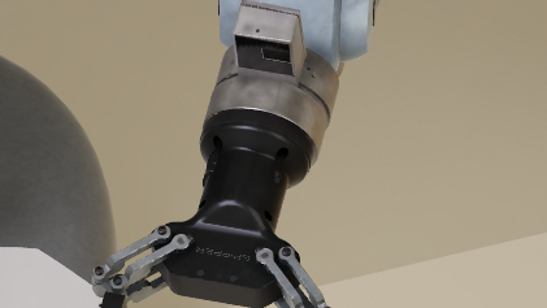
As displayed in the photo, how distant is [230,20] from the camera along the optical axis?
9.154 feet

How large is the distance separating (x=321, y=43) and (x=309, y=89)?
0.042 metres

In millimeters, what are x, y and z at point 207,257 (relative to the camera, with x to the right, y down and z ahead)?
(-40, 63, 2701)

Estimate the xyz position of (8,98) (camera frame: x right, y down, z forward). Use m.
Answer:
(-0.211, -0.044, 3.549)

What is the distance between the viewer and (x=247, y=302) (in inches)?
106.42

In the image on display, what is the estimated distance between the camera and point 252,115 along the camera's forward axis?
2.729 m

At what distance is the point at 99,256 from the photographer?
135.93 inches

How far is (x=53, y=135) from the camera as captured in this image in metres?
3.525

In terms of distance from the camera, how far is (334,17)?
9.102 ft

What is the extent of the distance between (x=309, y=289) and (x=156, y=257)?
9.6 cm

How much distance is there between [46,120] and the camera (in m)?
3.538

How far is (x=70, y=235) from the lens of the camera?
344.1cm

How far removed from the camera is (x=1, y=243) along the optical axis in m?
3.417

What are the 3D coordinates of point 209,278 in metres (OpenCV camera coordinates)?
(-0.038, 0.075, 2.693)
